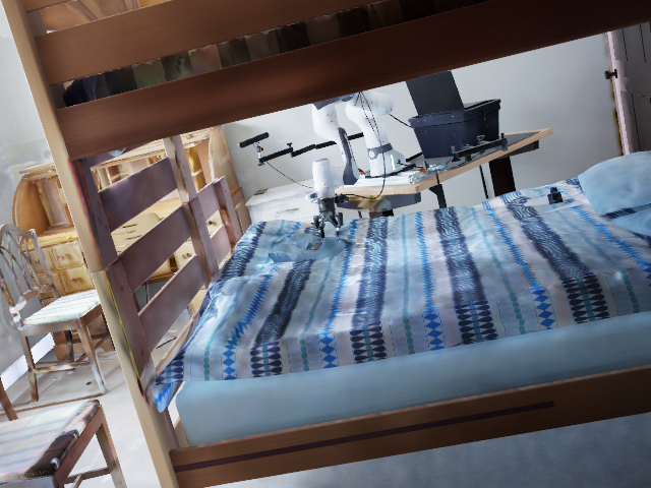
Relative to the point at <310, 9>, how far back does the point at <232, 400> sit, in meters? A rough figure will do. Digits only.
0.3
Tell me the distance from the camera to the patterned duvet at <248, 306>. [meters] A rough figure will do. Digits only.
2.5
Can you tell how far the blue pillow at <609, 195> is from the camera, in meters? A rough figure will do. Digits only.
2.8
